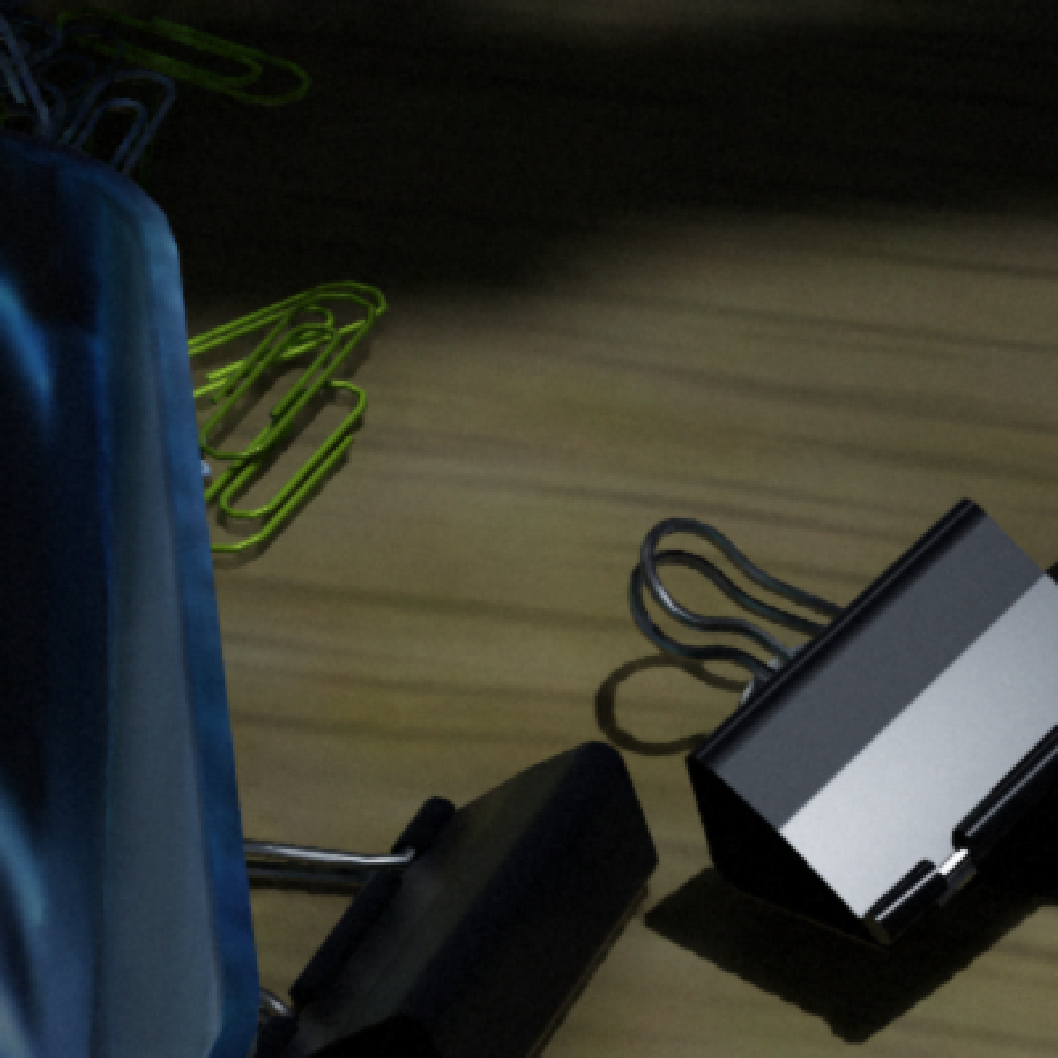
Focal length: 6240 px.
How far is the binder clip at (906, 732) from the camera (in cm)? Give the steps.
True span ≈ 3.8 cm
Opposite edges: (743, 896), (1055, 584)
Span in the image = sqrt((1055 - 743)^2 + (896 - 584)^2) = 441 px
Distance from the camera = focal length * true span / span in the image = 6240 * 3.8 / 441 = 53.8 cm
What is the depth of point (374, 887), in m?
0.541
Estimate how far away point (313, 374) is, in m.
0.611
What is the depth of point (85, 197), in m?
0.463
